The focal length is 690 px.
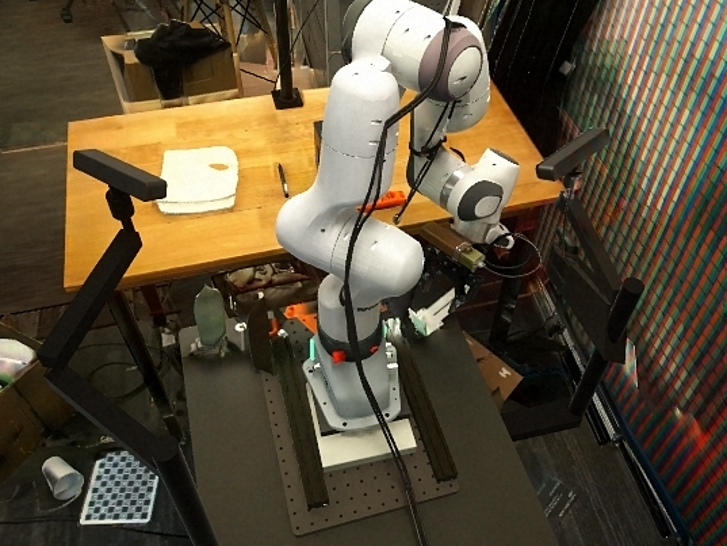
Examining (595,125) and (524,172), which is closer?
(524,172)

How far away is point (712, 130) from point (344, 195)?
37.47 inches

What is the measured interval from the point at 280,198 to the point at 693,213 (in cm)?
98.4

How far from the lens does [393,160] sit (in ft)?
3.28

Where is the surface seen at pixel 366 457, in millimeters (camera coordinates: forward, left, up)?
(1260, -5, -332)

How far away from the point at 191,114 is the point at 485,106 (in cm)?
107.2

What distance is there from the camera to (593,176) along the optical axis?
202.5cm

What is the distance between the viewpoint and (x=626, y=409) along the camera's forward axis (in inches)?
81.46

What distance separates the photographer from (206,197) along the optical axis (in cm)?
167.3

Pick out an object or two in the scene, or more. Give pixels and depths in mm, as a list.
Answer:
- white towel (206, 187): 1696 mm
- white bracket (421, 321): 1461 mm

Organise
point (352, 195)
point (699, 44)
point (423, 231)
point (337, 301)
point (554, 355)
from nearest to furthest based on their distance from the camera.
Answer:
1. point (352, 195)
2. point (337, 301)
3. point (423, 231)
4. point (699, 44)
5. point (554, 355)

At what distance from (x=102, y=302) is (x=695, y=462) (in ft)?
5.03

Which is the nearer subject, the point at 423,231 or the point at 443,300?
the point at 423,231

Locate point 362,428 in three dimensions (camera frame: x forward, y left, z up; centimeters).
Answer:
(127.3, 0.2, -28.4)

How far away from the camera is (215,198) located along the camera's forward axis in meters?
1.67

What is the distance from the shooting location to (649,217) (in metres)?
1.79

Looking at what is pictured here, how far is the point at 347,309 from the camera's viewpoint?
1102mm

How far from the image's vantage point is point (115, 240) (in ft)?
3.56
